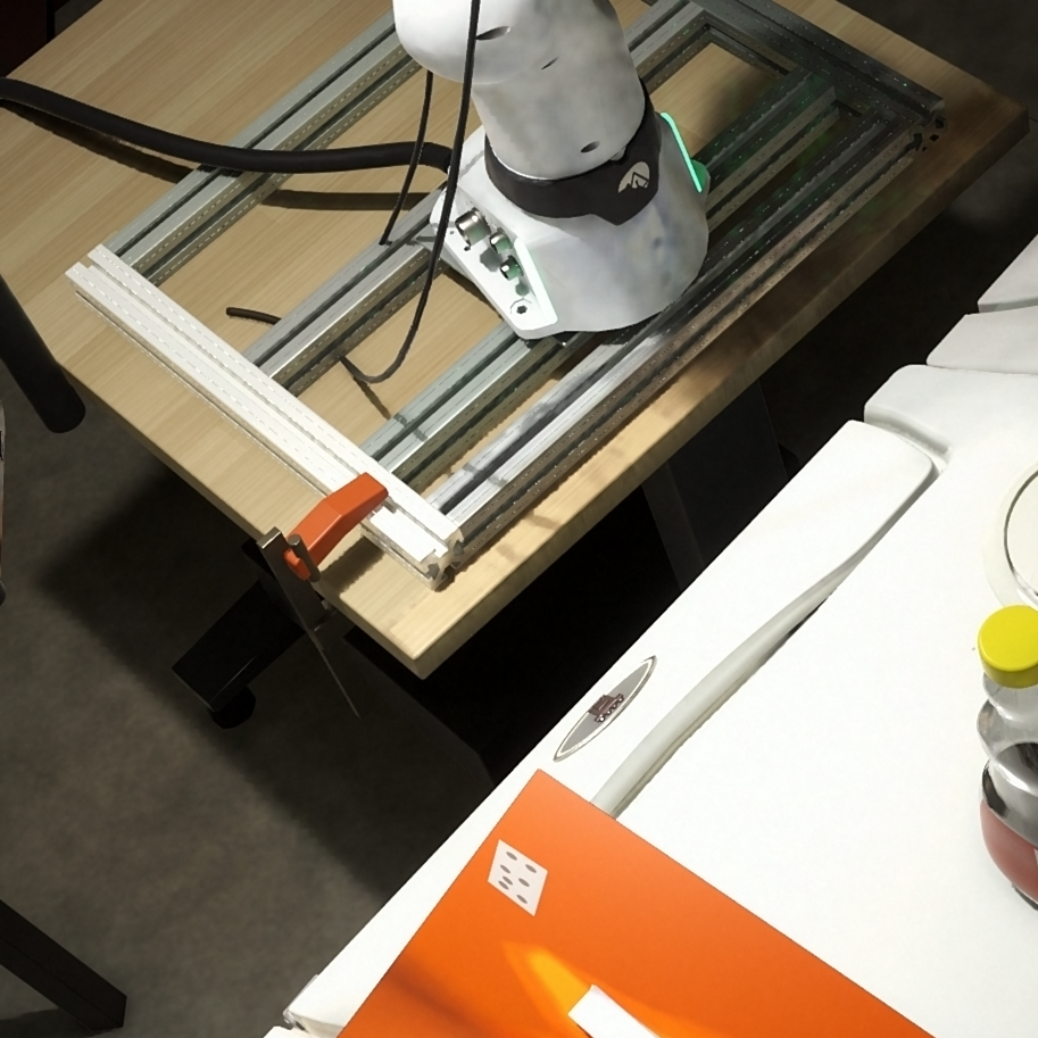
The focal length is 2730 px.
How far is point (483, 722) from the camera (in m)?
2.50
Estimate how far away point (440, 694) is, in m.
2.53
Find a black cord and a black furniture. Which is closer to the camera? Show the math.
Black cord: at (74, 114), depth ≈ 218.9 cm
Black furniture: at (74, 983), depth ≈ 267.5 cm
Depths: 218.9 < 267.5
Closer: black cord
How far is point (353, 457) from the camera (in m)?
1.94
